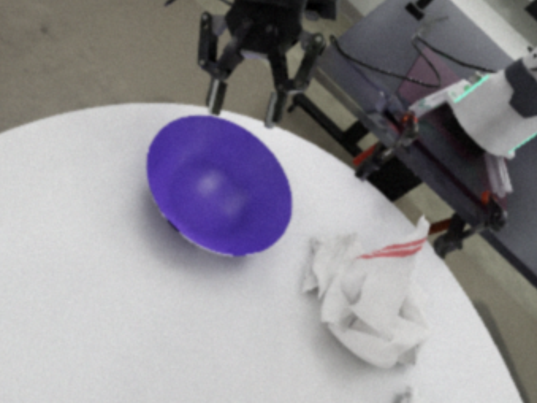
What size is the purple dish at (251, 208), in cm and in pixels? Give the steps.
Physical size ≈ 20.0 cm
Edge pixels: (162, 128), (276, 242)
Size in pixels = √((276 - 162)² + (242 - 128)²) = 161 px
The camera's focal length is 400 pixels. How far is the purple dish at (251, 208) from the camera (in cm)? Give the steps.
Depth = focal length · physical size / size in pixels = 400 · 20.0 / 161 = 49.7 cm
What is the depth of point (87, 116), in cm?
50.5
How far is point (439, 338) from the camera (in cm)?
61.7
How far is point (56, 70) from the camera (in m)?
1.431
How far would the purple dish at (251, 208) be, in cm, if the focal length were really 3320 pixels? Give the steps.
Depth = focal length · physical size / size in pixels = 3320 · 20.0 / 161 = 412.4 cm
